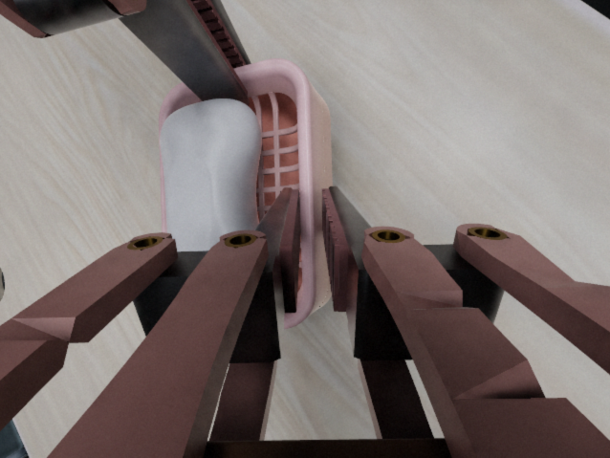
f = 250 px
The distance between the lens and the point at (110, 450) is 0.017 meters.
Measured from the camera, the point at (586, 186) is 0.118 meters away.
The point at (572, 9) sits 0.118 meters from the camera.
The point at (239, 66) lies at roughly 0.118 meters from the camera.
